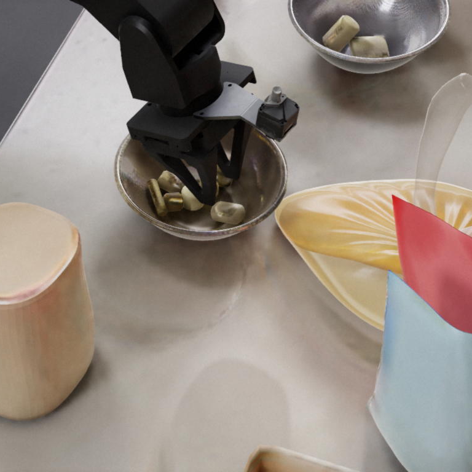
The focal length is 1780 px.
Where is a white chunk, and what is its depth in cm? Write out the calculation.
Location: (234, 209)
Edges: (210, 209), (245, 215)
Span in the image = √((245 − 210)² + (215 − 209)²) = 36 px
Actual span ≈ 3.0 cm
Distance = focal length × actual span / span in the image = 1780 × 3.0 / 36 = 148.3 cm
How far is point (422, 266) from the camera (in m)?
1.33
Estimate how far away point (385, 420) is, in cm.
133.0
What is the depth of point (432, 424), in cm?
127.2
